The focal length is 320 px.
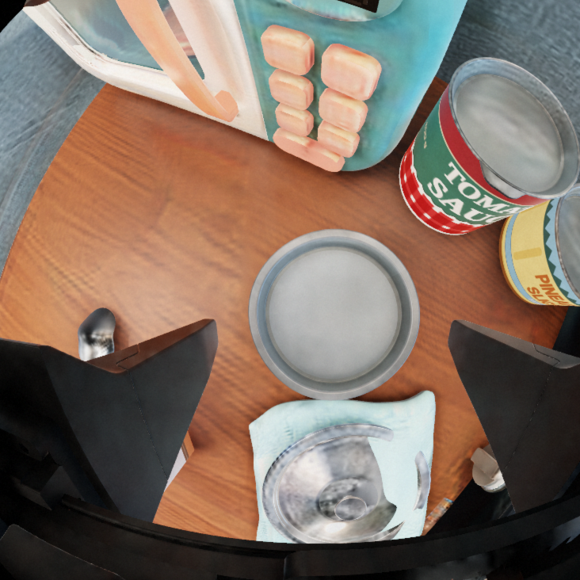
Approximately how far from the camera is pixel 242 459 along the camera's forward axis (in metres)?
0.173

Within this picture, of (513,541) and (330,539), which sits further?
(330,539)

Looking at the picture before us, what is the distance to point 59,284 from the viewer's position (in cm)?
18.1

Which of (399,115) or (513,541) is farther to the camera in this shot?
(399,115)

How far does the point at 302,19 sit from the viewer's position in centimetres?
6.7

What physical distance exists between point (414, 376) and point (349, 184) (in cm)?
11.8

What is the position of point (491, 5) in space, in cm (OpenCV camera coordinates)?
(10.9, -15.5, 9.5)

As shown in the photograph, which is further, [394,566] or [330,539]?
[330,539]

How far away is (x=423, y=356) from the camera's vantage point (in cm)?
16.9

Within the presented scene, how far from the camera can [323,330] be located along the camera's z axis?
0.404 ft

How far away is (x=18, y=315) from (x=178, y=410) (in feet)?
0.688

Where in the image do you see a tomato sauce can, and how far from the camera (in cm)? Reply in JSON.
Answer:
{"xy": [501, 131], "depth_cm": 9.5}

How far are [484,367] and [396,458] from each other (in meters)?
0.098

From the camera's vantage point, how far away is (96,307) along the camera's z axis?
17.9cm

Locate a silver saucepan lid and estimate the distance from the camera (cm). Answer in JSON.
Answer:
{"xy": [331, 508], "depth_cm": 15.2}

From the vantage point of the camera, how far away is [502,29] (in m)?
0.106

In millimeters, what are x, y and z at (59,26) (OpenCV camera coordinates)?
(-141, -161, 107)

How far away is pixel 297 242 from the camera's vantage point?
117 millimetres

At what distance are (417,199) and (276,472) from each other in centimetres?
16.7
